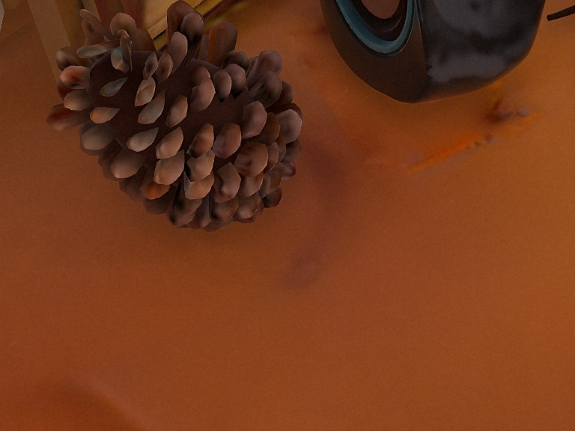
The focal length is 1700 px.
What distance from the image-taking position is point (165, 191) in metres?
0.524

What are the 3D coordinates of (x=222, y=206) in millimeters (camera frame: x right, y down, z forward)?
(-20, -3, 534)

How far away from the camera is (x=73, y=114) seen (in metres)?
0.519

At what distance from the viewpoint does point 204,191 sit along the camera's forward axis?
1.701 ft

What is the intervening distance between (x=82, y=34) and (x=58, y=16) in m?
0.011

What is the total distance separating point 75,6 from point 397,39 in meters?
0.110

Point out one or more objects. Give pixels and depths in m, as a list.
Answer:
- brown pine cone (133, 99): 0.503 m

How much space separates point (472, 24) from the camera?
56.9cm

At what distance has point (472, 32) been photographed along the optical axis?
56.8 centimetres

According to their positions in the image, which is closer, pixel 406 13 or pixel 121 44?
pixel 121 44

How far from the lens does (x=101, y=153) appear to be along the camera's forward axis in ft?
1.771

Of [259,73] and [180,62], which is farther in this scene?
[259,73]

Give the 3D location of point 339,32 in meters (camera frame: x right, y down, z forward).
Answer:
(0.019, -0.066, 0.613)

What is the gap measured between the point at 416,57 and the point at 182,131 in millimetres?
94

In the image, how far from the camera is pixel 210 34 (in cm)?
55.2

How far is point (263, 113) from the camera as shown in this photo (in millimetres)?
525

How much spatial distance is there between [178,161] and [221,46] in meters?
0.051

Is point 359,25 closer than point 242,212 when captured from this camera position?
No
